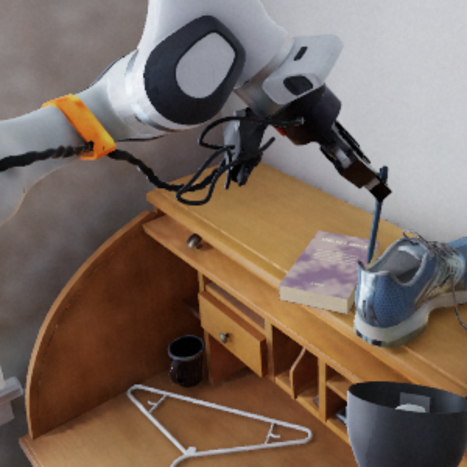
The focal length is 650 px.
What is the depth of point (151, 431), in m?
1.285
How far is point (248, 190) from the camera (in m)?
1.286
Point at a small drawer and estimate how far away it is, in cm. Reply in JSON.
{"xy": [235, 335], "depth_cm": 122.2}
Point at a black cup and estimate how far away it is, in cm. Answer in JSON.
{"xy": [182, 361], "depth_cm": 135.1}
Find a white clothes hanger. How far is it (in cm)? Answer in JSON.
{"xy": [302, 441], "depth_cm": 124.9}
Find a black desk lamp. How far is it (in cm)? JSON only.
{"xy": [400, 445], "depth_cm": 60.6}
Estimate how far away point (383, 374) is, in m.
0.885
